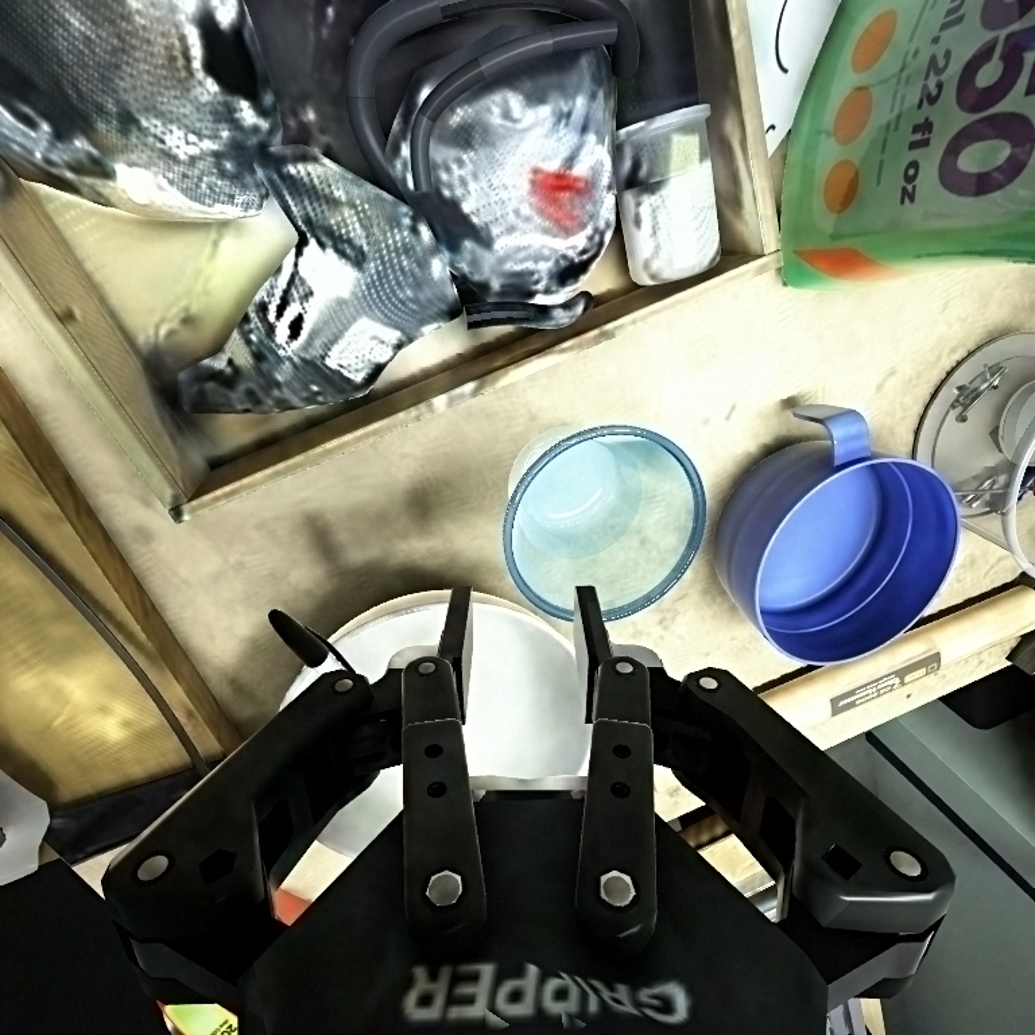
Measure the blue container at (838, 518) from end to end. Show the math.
Real size ≈ 10.8 cm
Edge pixels: (763, 636), (900, 456)
Size in pixels = √((900 − 763)² + (636 − 456)²) = 226 px
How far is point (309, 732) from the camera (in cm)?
12.3
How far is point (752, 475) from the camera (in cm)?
29.8
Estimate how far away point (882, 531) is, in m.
0.328
